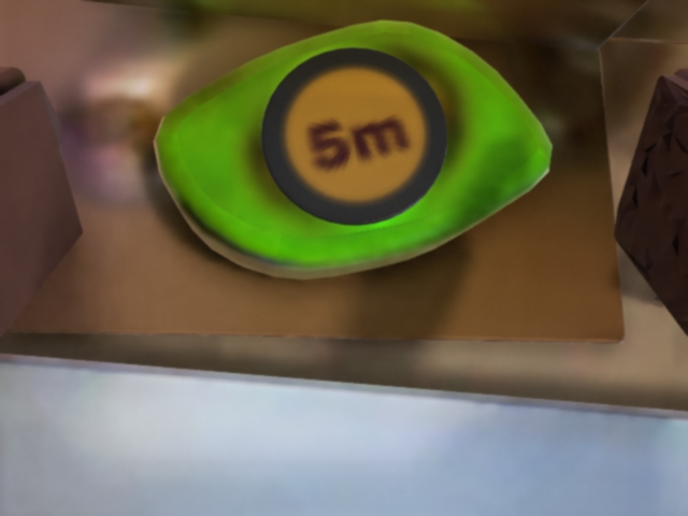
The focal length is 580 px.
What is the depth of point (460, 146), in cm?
11.1
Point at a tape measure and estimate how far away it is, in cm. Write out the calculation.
Pixel: (334, 135)
Opposite edges: (192, 229), (500, 75)
Size in the image = √((500 - 192)² + (229 - 75)²) = 344 px
Real size ≈ 6.7 cm
Depth = focal length × real size / size in the image = 580 × 6.7 / 344 = 11.3 cm
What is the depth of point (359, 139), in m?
0.109
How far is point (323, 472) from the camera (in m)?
0.076
